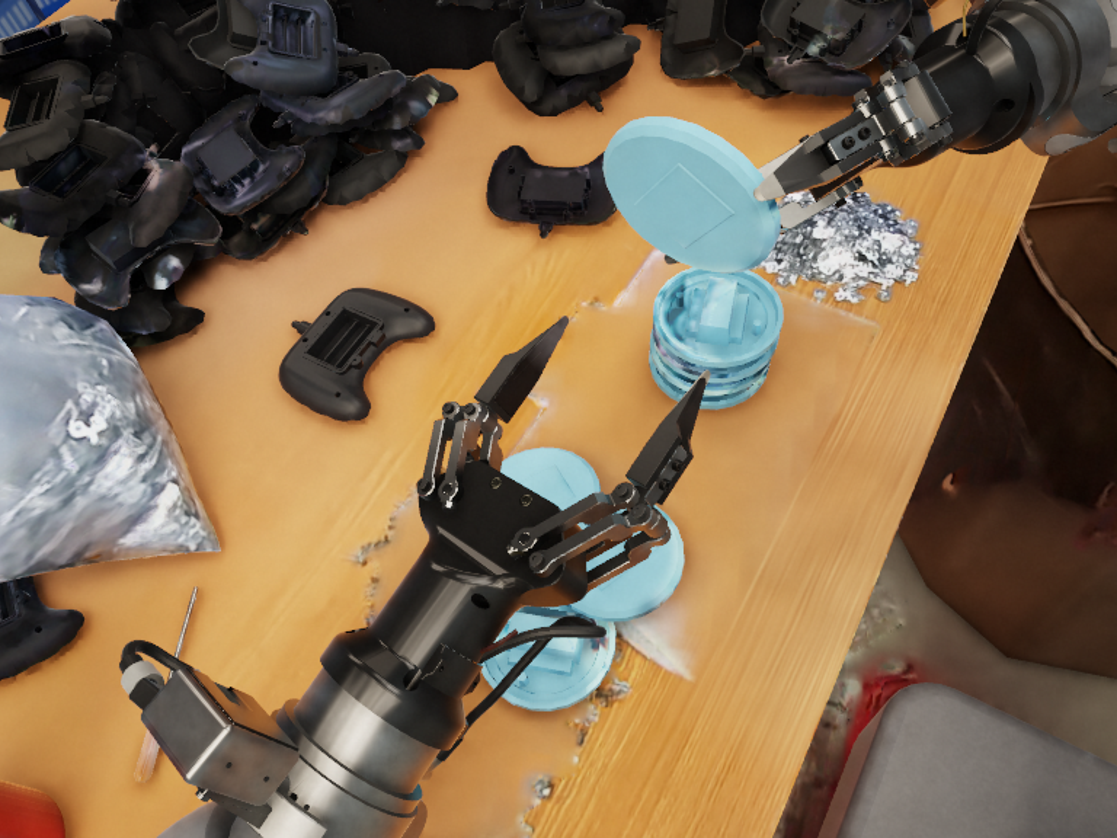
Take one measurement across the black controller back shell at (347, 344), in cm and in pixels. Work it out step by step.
Actual span: about 11.5 cm
Opposite edges: (302, 404), (388, 293)
Apparent span = sqrt((388 - 302)^2 + (404 - 293)^2) = 140 px
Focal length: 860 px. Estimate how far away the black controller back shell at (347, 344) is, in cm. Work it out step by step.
Depth = focal length * actual span / apparent span = 860 * 11.5 / 140 = 70.6 cm
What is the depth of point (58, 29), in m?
0.76
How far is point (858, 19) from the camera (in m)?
0.77
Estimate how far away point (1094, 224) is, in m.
1.18
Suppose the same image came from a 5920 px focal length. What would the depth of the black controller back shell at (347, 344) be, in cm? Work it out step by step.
Depth = focal length * actual span / apparent span = 5920 * 11.5 / 140 = 486.3 cm
